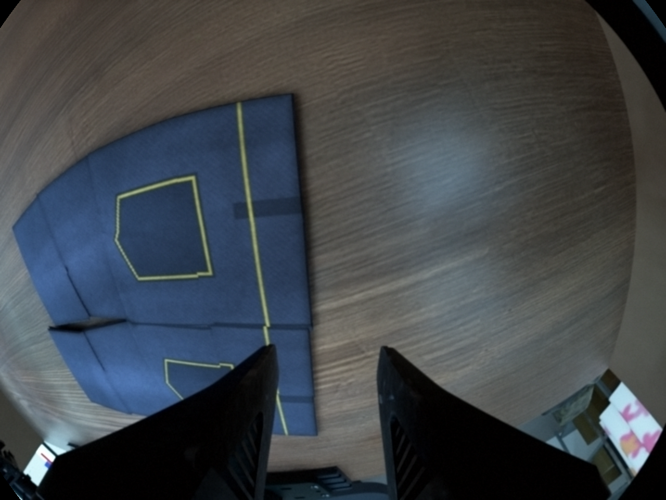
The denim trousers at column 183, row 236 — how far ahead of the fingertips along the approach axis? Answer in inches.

About 3.0 inches

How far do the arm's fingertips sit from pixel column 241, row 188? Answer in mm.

About 104 millimetres

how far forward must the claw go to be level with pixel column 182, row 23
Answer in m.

About 0.083 metres

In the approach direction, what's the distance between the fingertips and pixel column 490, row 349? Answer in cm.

About 8.1 centimetres

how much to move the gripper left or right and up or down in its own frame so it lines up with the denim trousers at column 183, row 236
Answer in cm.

9.1 centimetres left, then 2.2 centimetres up

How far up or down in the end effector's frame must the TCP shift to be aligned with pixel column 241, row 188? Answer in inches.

1.9 inches up

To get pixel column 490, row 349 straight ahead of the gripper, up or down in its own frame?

Down

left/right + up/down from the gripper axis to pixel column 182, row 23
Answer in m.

0.091 metres left, then 0.160 metres up

